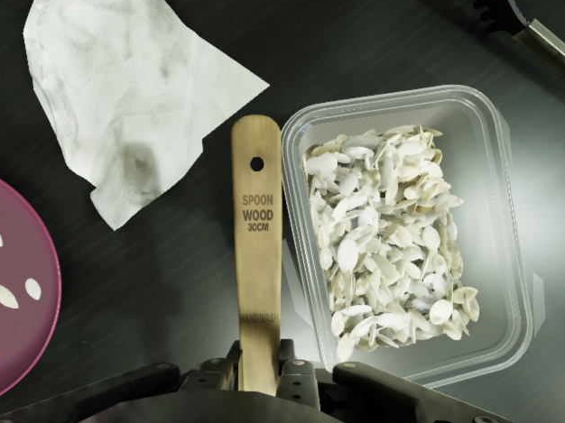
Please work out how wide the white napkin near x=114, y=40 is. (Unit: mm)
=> 161 millimeters
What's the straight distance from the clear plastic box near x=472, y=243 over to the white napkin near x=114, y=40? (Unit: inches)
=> 11.8 inches
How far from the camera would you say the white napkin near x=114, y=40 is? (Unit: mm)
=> 244 millimeters
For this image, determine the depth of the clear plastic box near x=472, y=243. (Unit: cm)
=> 22.5 centimeters
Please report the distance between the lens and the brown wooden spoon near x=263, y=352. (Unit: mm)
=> 150 millimeters
